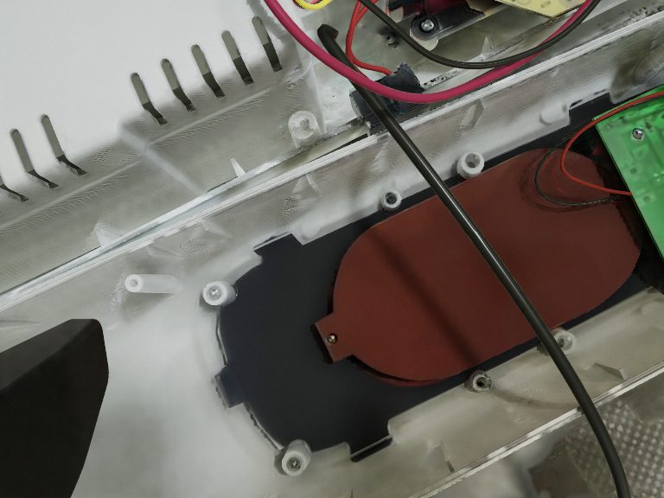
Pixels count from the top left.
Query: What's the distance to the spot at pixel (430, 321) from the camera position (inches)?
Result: 10.0in.
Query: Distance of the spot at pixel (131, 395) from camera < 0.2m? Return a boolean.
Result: False
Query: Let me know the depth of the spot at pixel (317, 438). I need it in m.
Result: 0.258m.
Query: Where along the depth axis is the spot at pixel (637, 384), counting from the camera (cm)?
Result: 20.5cm.
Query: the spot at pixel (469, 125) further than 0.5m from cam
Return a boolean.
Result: False
